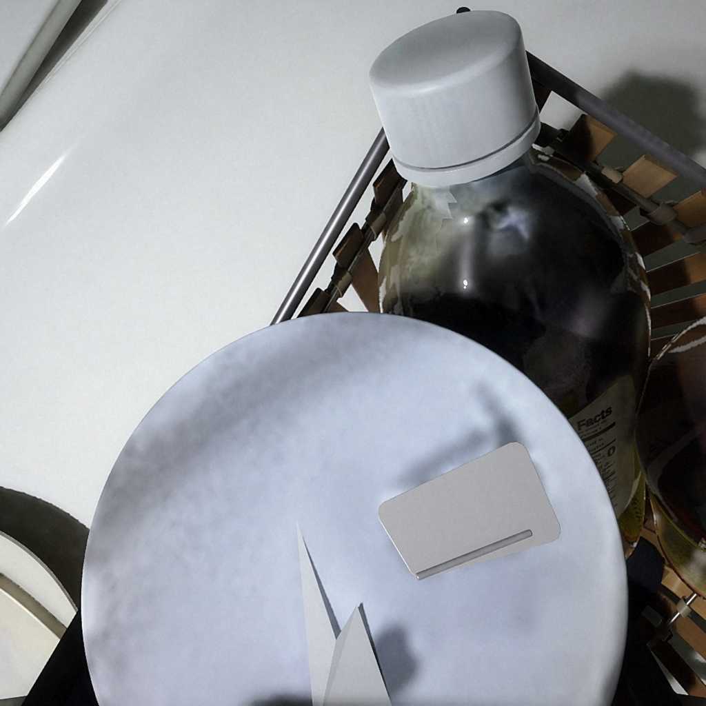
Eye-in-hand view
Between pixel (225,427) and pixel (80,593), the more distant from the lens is pixel (80,593).
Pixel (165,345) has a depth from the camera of 26.1 cm.
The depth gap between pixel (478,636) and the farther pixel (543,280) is 3.4 cm.
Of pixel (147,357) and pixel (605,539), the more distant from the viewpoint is pixel (147,357).
